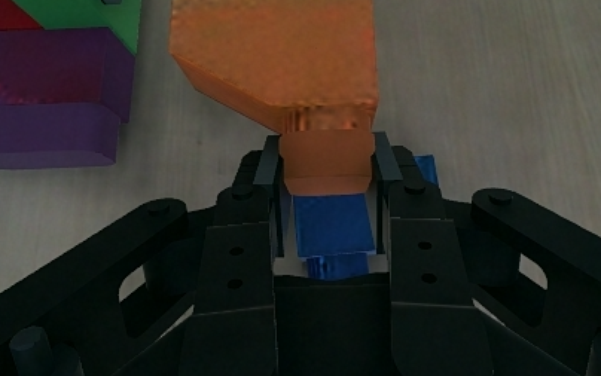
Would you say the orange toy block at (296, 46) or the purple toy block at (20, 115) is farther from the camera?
The purple toy block.
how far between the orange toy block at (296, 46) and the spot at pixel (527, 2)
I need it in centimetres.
Roughly 18.6 cm.
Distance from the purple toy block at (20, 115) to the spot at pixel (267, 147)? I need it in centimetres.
Roughly 13.1 cm.
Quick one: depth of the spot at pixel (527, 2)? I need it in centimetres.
Roughly 26.0 cm.
